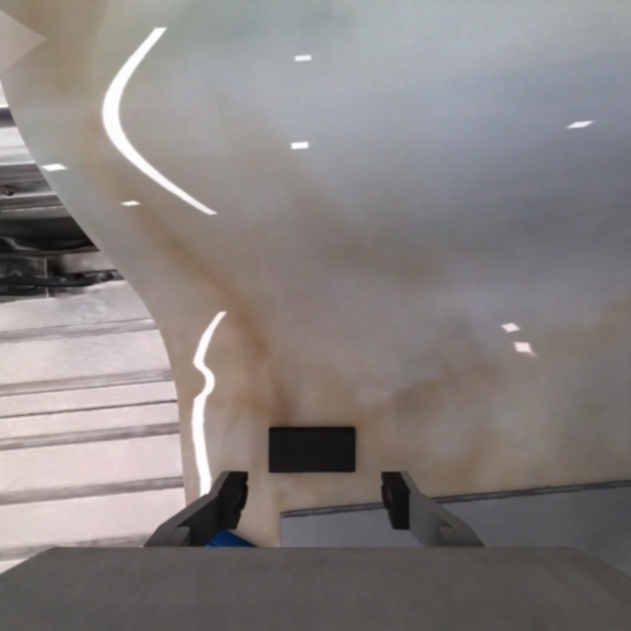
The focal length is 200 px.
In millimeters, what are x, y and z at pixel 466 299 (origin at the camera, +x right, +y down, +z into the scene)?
(111, -12, 145)

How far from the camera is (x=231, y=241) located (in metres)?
0.104

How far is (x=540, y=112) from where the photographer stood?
8.1 cm

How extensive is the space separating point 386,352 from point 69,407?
0.242m

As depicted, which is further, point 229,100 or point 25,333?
point 25,333

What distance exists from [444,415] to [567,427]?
96mm

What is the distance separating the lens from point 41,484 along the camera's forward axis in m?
0.145

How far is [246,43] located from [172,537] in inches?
7.48

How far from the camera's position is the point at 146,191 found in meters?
0.087

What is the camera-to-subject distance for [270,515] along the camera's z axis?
0.147 metres

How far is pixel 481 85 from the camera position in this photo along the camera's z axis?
0.077m

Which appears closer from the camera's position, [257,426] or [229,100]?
[229,100]

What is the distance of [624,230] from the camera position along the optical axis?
0.124 metres

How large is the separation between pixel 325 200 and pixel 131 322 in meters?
0.180

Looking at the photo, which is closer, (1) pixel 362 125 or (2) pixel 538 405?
(1) pixel 362 125

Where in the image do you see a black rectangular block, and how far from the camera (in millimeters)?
(320, 441), 143 millimeters

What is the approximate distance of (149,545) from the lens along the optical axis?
0.074 metres

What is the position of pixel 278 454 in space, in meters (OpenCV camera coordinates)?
(-0.027, 0.101, 0.143)
